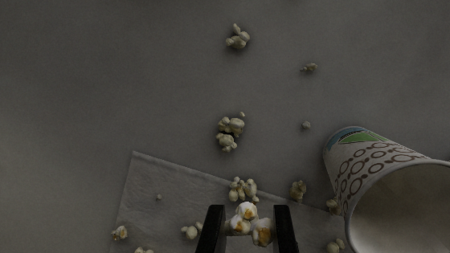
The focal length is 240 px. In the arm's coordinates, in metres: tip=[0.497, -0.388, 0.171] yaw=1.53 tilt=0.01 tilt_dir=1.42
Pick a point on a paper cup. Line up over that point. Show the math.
Paper cup: at (410, 232)
Spot straight below the gripper: (251, 122)
Offset right in the image ≈ 0.128 m
Offset up in the image ≈ -0.065 m
Image right, in the arm's axes = (cos(yaw), sin(yaw)) = (cos(1.53), sin(1.53)) = (0.041, 0.999)
Image up, in the arm's axes = (-sin(yaw), cos(yaw)) = (-0.999, 0.041)
Move = offset right × image right + offset up × image up = 0.128 × (0.041, 0.999) + (-0.065) × (-0.999, 0.041) = (0.070, 0.125) m
Target = tip + move = (0.497, -0.388) + (0.070, 0.125) = (0.567, -0.263) m
Distance to move = √(0.070² + 0.125²) = 0.143 m
Lined up to begin with (within 0.02 m)? 0.143 ≥ 0.02, so no
